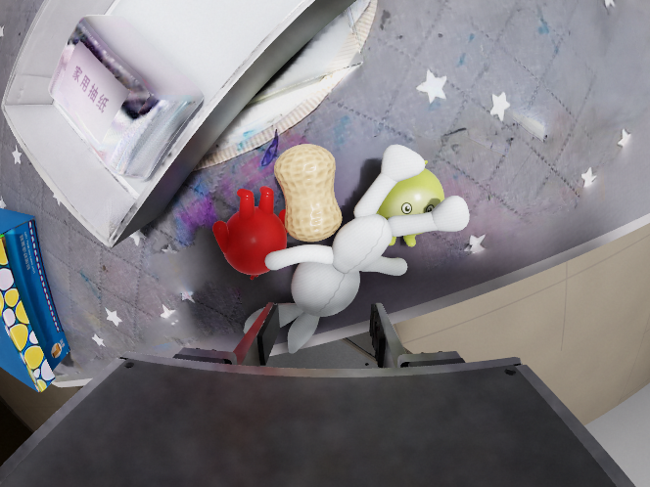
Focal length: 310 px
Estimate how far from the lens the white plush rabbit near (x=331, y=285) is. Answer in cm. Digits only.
21
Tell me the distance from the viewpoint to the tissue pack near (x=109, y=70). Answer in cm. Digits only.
15
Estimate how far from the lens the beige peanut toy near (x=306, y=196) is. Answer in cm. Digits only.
20
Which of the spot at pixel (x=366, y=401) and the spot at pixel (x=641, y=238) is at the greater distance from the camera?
spot at pixel (x=641, y=238)
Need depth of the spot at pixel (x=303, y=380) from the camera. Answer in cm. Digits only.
10
